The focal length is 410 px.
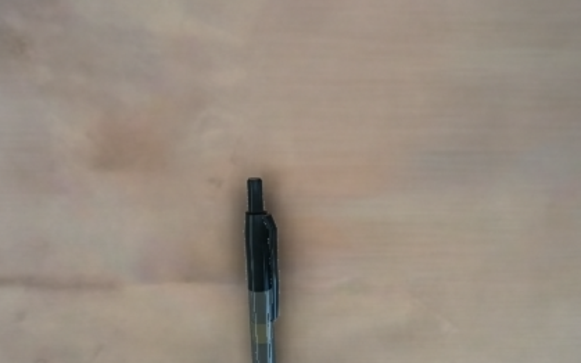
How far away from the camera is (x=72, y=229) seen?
0.158 metres

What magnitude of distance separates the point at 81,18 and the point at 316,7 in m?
0.081

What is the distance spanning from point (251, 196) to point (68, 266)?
8.0 cm

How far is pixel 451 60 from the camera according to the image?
0.479 ft

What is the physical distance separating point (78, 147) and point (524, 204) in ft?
0.561

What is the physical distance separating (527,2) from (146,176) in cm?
15.0

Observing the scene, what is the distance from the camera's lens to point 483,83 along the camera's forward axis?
0.148m

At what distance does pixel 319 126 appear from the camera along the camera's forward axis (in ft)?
0.494

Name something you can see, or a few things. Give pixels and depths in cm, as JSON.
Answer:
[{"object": "black pen", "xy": [258, 287], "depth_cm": 15.2}]

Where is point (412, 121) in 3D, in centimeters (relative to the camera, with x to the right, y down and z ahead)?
(4.5, -2.2, 15.0)

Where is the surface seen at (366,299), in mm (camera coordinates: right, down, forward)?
(31, 49, 165)

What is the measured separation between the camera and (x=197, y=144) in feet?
0.498

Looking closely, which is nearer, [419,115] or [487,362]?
[419,115]

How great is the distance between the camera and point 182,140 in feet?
0.497

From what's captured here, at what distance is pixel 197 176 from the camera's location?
0.506 ft

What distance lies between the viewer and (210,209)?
157 millimetres

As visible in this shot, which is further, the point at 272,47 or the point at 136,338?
the point at 136,338
